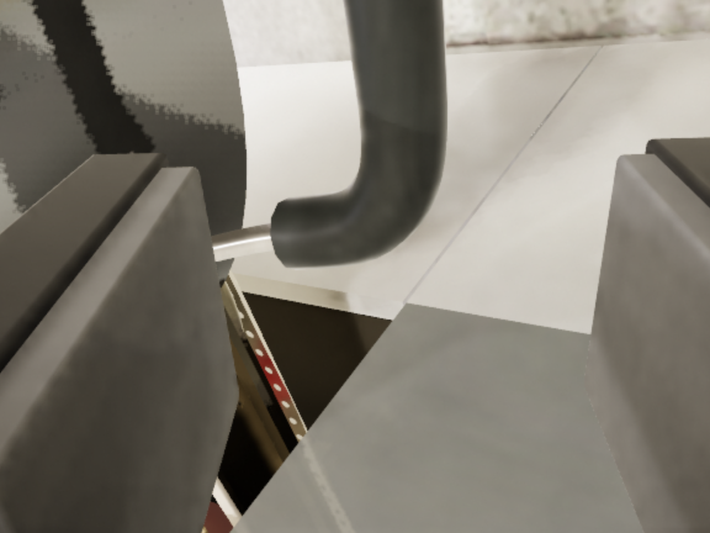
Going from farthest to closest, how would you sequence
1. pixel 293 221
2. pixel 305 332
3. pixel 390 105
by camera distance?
1. pixel 305 332
2. pixel 293 221
3. pixel 390 105

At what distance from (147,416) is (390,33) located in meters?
0.056

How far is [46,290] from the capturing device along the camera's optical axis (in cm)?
4.0

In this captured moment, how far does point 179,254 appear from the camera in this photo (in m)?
0.054

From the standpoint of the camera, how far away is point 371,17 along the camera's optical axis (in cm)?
8.1

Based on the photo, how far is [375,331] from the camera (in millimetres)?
457

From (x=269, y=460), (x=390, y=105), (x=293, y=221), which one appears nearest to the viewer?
(x=390, y=105)

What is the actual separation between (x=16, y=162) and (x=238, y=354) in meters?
0.258

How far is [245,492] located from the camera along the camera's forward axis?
37.7cm

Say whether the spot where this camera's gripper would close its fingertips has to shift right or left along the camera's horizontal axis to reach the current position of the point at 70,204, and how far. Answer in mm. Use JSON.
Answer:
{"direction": "left", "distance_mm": 27}

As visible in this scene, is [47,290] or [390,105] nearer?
[47,290]

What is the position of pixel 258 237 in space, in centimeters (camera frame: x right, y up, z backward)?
(-1.7, 0.5, -12.0)

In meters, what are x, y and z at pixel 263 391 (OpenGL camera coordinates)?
(-0.049, -0.068, -0.362)

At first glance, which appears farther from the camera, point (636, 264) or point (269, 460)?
point (269, 460)

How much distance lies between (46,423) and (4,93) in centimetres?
7.2

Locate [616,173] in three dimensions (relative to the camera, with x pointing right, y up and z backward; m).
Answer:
(0.023, 0.008, -0.058)

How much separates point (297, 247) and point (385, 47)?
0.040 m

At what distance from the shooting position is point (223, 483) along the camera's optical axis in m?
0.347

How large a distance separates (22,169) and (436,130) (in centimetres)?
5.8

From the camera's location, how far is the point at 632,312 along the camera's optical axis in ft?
0.180

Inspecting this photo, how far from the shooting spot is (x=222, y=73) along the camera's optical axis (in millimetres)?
120

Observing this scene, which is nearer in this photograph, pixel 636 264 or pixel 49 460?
pixel 49 460

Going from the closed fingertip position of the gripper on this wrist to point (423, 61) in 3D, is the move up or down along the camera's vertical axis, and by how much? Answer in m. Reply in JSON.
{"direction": "up", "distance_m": 0.028}

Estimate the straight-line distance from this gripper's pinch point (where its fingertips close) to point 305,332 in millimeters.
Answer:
447

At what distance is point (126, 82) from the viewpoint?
0.104 meters

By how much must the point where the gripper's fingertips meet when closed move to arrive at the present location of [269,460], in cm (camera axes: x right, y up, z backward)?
(-5.5, -11.1, -32.4)

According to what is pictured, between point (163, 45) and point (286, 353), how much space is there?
17.67 inches
